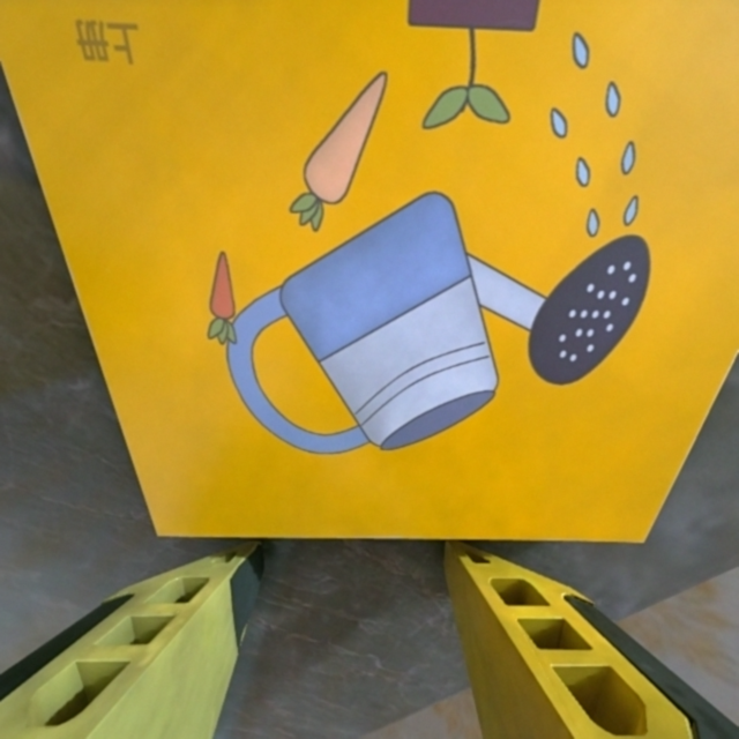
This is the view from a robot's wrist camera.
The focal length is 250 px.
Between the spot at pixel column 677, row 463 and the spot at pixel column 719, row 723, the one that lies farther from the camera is the spot at pixel column 677, row 463.
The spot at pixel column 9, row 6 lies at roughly 3.8 cm from the camera.
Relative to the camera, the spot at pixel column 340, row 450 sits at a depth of 6.3 cm.
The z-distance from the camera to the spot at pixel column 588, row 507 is 6.9 cm.
